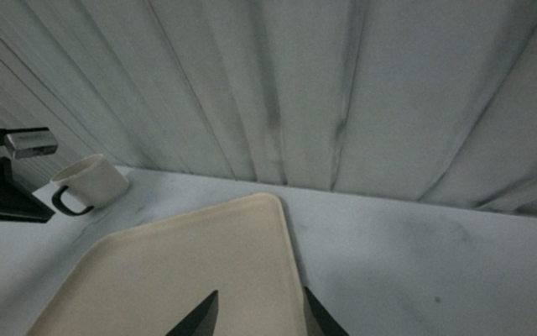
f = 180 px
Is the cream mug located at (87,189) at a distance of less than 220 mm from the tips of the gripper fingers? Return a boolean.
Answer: False
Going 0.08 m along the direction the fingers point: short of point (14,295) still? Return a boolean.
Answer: True
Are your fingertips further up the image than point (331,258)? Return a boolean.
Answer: False
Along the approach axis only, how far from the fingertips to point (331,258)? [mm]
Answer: 107 mm
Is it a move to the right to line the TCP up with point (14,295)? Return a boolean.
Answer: False
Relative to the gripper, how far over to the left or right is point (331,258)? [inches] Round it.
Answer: Right 3 in
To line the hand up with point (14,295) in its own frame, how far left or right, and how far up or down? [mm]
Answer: Left 362 mm and down 133 mm
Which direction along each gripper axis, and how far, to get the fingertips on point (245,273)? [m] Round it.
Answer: Left 0.02 m, down 0.06 m and forward 0.11 m
